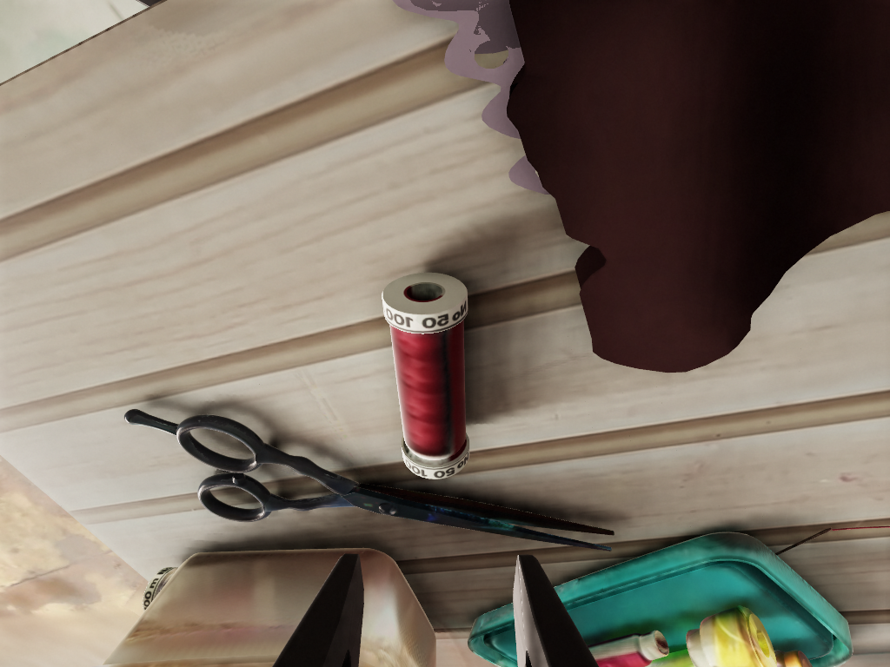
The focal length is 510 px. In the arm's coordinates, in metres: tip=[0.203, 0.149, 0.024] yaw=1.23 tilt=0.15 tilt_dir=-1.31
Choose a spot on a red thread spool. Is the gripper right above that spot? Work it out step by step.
Red thread spool: at (408, 304)
Where the gripper would land: (462, 402)
Offset right in the image: about -0.013 m
Offset up in the image: about 0.033 m
Image right, in the arm's axes = (cos(yaw), sin(yaw)) = (cos(1.23), sin(1.23)) = (0.334, 0.942)
Image up, in the arm's axes = (-sin(yaw), cos(yaw)) = (-0.942, 0.334)
Move = offset right * image right + offset up * image up = -0.013 * (0.334, 0.942) + 0.033 * (-0.942, 0.334) = (-0.035, -0.001) m
New position = tip + move = (0.203, 0.149) + (-0.035, -0.001) = (0.168, 0.148) m
Distance to move = sqrt((-0.035)^2 + (-0.001)^2) = 0.035 m
Lined up (within 0.02 m)? 0.035 >= 0.02, so no
